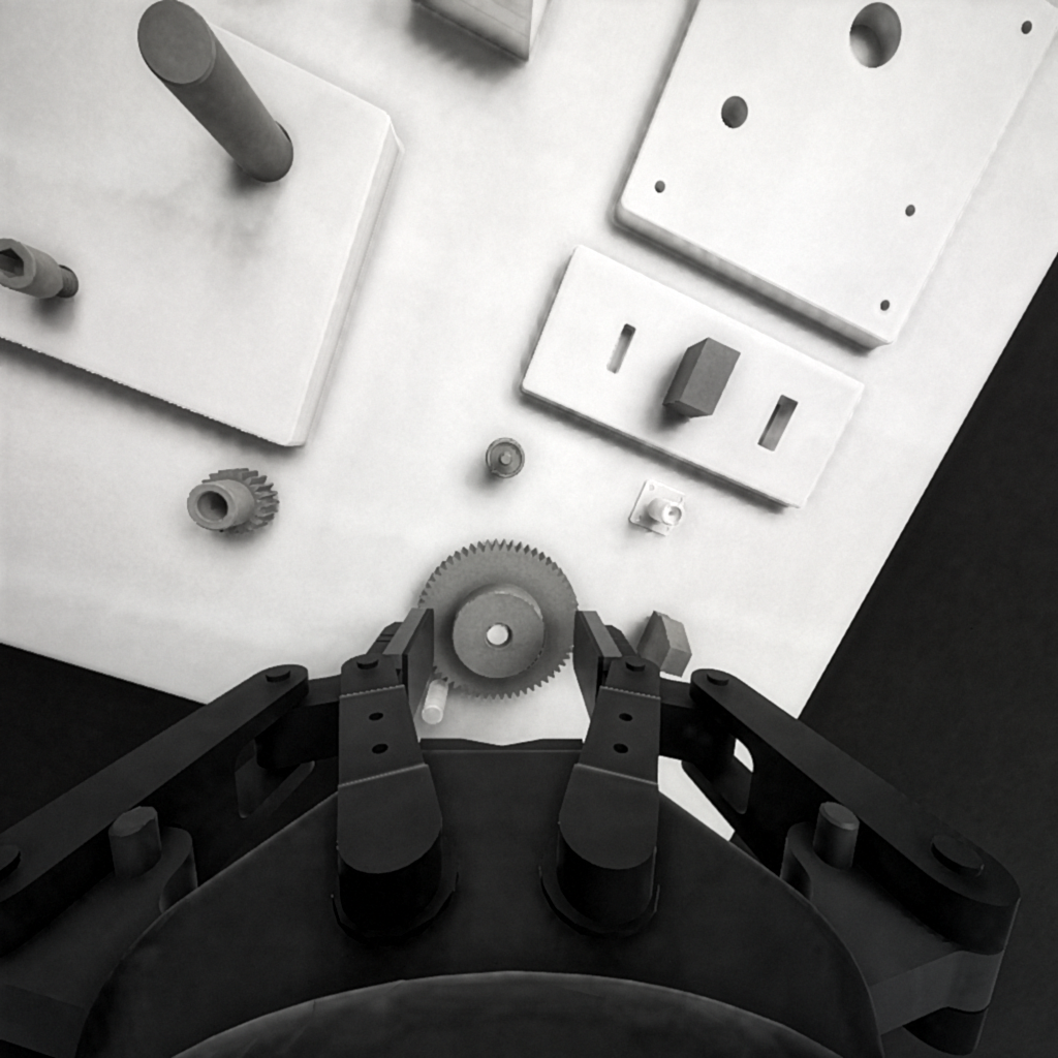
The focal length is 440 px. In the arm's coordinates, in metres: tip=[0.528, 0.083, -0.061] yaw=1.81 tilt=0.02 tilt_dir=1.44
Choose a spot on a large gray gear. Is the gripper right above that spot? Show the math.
Large gray gear: at (460, 620)
Spot straight below the gripper: (503, 630)
Offset right in the picture ≈ -0.015 m
Offset up in the picture ≈ 0.005 m
Picture right, in the arm's axes = (cos(yaw), sin(yaw)) = (cos(1.81), sin(1.81)) = (-0.237, 0.972)
Picture up, in the arm's axes = (-sin(yaw), cos(yaw)) = (-0.972, -0.237)
Move = offset right · picture right + offset up · picture up = -0.015 · (-0.237, 0.972) + 0.005 · (-0.972, -0.237) = (-0.001, -0.016) m
Target = tip + move = (0.528, 0.083) + (-0.001, -0.016) = (0.527, 0.067) m
Length of the move = √((-0.001)² + (-0.016)²) = 0.016 m
Lined up (within 0.02 m)? 0.016 < 0.02, so yes
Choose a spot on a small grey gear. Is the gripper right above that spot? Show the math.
Small grey gear: at (221, 498)
Spot straight below the gripper: (503, 630)
Offset right in the picture ≈ -0.099 m
Offset up in the picture ≈ 0.044 m
Picture right, in the arm's axes = (cos(yaw), sin(yaw)) = (cos(1.81), sin(1.81)) = (-0.237, 0.972)
Picture up, in the arm's axes = (-sin(yaw), cos(yaw)) = (-0.972, -0.237)
Move = offset right · picture right + offset up · picture up = -0.099 · (-0.237, 0.972) + 0.044 · (-0.972, -0.237) = (-0.019, -0.107) m
Target = tip + move = (0.528, 0.083) + (-0.019, -0.107) = (0.509, -0.024) m
Length of the move = √((-0.019)² + (-0.107)²) = 0.109 m
Lined up (within 0.02 m)? 0.109 ≥ 0.02, so no
